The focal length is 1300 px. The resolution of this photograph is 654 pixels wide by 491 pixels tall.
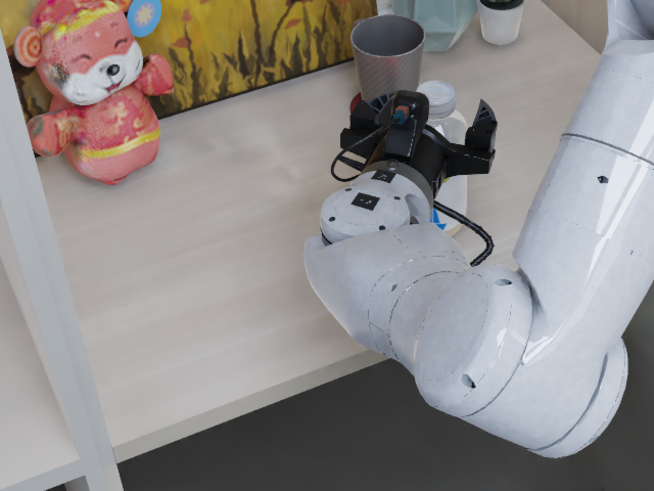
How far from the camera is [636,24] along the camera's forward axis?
854 mm

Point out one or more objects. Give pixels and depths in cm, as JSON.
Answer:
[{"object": "red plush toy", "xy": [115, 143], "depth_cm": 146.4}]

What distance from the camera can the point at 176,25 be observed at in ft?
5.068

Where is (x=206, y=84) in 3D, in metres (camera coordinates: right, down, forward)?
(-0.148, -0.198, 1.597)

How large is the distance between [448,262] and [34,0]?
709 mm

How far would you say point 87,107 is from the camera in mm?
1449

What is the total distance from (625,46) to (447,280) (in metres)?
0.212

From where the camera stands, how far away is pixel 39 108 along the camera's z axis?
152.7cm

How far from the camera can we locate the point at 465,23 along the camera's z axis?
5.408 feet

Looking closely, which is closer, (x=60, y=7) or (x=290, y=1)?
(x=60, y=7)

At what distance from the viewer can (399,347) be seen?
0.929m

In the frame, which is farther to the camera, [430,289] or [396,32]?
[396,32]

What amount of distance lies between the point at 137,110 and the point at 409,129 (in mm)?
411

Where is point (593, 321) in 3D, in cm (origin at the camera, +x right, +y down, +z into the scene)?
(16.2, 4.6, 78.9)

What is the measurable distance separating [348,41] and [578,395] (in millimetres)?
923

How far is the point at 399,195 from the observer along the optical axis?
1.123 metres

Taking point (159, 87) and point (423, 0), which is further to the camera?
point (423, 0)

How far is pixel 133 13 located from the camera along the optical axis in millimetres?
1461
